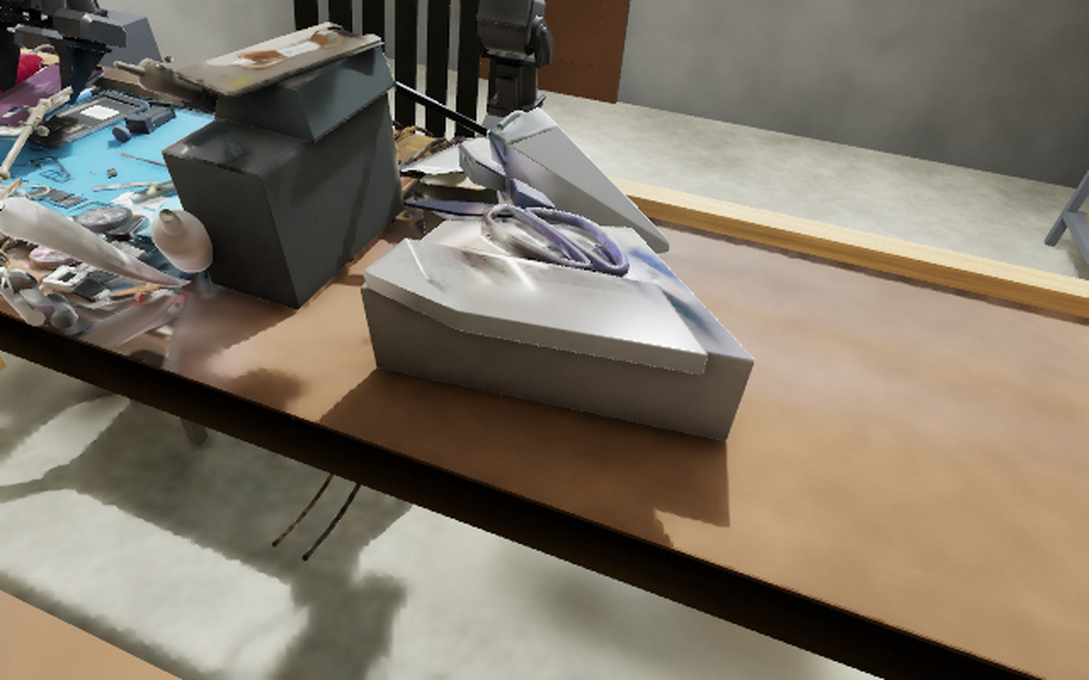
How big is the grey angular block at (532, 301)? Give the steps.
True size: about 21.9 cm
Edges: (364, 271), (690, 331)
Size in the image = sqrt((690 - 364)^2 + (331 - 271)^2) = 331 px
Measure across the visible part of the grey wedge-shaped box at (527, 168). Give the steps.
True size: about 8.4 cm
Edges: (498, 198), (564, 132)
Size in the image = sqrt((564 - 498)^2 + (198 - 132)^2) = 93 px
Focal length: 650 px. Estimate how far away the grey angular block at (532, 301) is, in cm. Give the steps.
Distance = focal length * true size / size in the image = 650 * 21.9 / 331 = 43.0 cm
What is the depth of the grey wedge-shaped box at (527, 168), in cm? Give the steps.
Distance = focal length * true size / size in the image = 650 * 8.4 / 93 = 58.7 cm
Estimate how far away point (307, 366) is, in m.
0.502
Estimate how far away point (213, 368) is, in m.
0.491
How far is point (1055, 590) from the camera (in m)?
0.391
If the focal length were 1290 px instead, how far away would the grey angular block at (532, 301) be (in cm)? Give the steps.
Distance = focal length * true size / size in the image = 1290 * 21.9 / 331 = 85.4 cm
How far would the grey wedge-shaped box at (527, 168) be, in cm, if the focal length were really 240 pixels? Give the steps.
Distance = focal length * true size / size in the image = 240 * 8.4 / 93 = 21.7 cm
